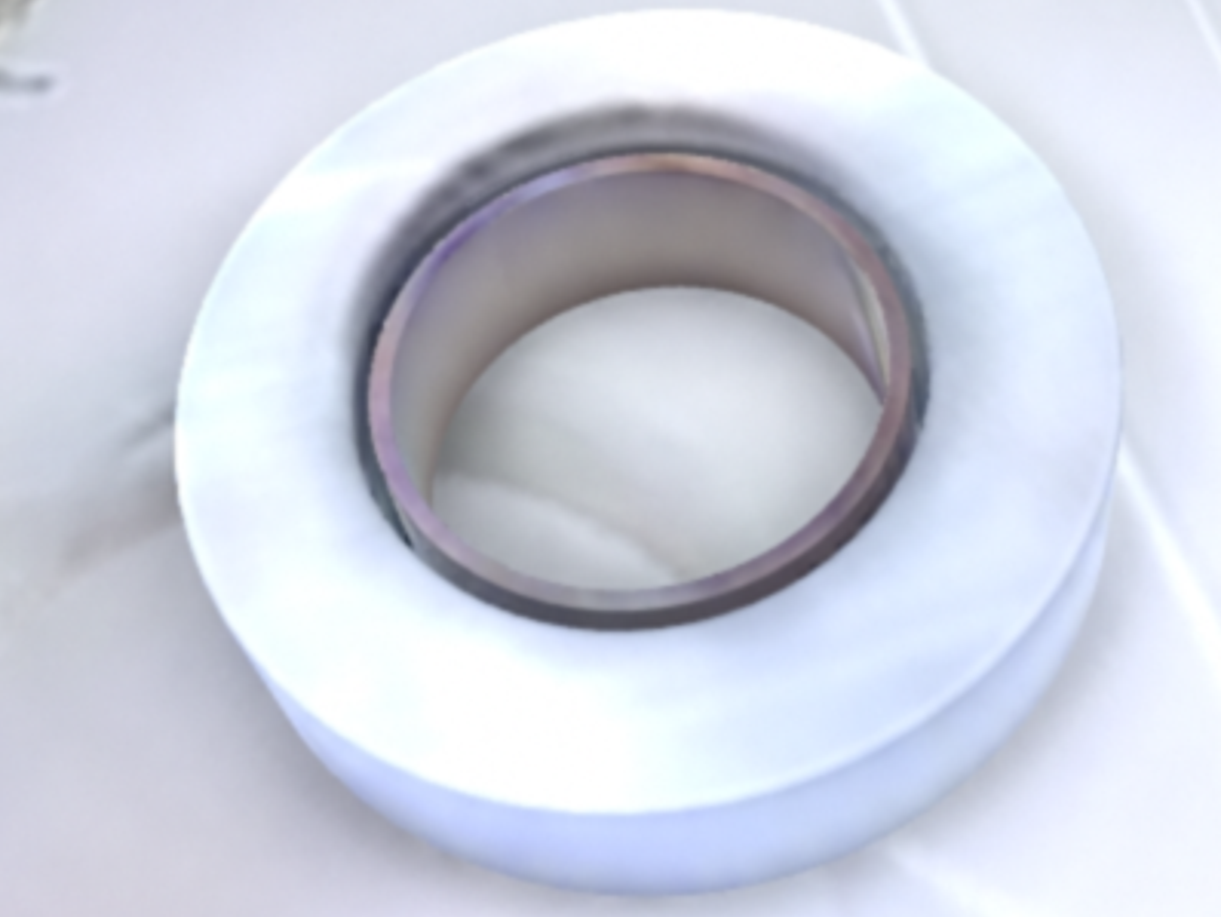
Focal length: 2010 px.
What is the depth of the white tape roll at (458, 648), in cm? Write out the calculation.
Actual span ≈ 13.9 cm
Edges: (175, 452), (1119, 452)
Apparent span = 1119 - 175 = 944 px
Distance from the camera = focal length · actual span / apparent span = 2010 · 13.9 / 944 = 29.6 cm
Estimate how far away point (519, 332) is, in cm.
34.8
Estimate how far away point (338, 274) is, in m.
0.319
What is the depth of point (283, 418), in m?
0.306
